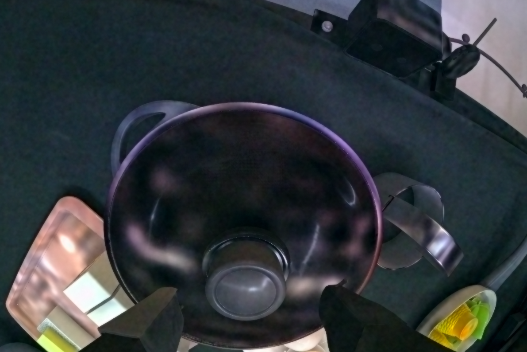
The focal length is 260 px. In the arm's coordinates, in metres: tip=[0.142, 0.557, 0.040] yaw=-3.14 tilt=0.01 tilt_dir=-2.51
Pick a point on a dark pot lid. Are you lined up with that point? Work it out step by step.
Dark pot lid: at (297, 209)
Spot straight below the gripper: (250, 283)
Error right in the picture ≈ 0.016 m
Error up in the picture ≈ 0.029 m
Picture right, in the arm's axes = (cos(yaw), sin(yaw)) = (cos(-3.14), sin(-3.14)) = (-1.000, -0.002)
Picture up, in the arm's axes = (-sin(yaw), cos(yaw)) = (0.002, -1.000)
Move = error right × picture right + error up × picture up = 0.016 × (-1.000, -0.002) + 0.029 × (0.002, -1.000) = (-0.016, -0.029) m
New position = tip + move = (0.142, 0.557) + (-0.016, -0.029) = (0.126, 0.528) m
Distance to move = √((-0.016)² + (-0.029)²) = 0.033 m
Lined up (within 0.02 m)? 0.033 ≥ 0.02, so no
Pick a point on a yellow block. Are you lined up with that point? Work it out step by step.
Yellow block: at (47, 341)
Spot straight below the gripper: (250, 283)
Error right in the picture ≈ -0.177 m
Error up in the picture ≈ -0.127 m
Picture right, in the arm's axes = (cos(yaw), sin(yaw)) = (cos(-3.14), sin(-3.14)) = (-1.000, -0.002)
Picture up, in the arm's axes = (-sin(yaw), cos(yaw)) = (0.002, -1.000)
Move = error right × picture right + error up × picture up = -0.177 × (-1.000, -0.002) + (-0.127) × (0.002, -1.000) = (0.177, 0.127) m
New position = tip + move = (0.142, 0.557) + (0.177, 0.127) = (0.319, 0.684) m
Distance to move = √(0.177² + 0.127²) = 0.218 m
Lined up (within 0.02 m)? 0.218 ≥ 0.02, so no
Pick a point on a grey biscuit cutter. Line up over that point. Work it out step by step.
Grey biscuit cutter: at (403, 251)
Spot straight below the gripper: (250, 283)
Error right in the picture ≈ 0.108 m
Error up in the picture ≈ -0.027 m (measured parallel to the ground, though from here the point appears above the landing spot)
Picture right, in the arm's axes = (cos(yaw), sin(yaw)) = (cos(-3.14), sin(-3.14)) = (-1.000, -0.002)
Picture up, in the arm's axes = (-sin(yaw), cos(yaw)) = (0.002, -1.000)
Move = error right × picture right + error up × picture up = 0.108 × (-1.000, -0.002) + (-0.027) × (0.002, -1.000) = (-0.108, 0.027) m
New position = tip + move = (0.142, 0.557) + (-0.108, 0.027) = (0.034, 0.584) m
Distance to move = √((-0.108)² + 0.027²) = 0.111 m
Already lined up (within 0.02 m)? 0.111 ≥ 0.02, so no
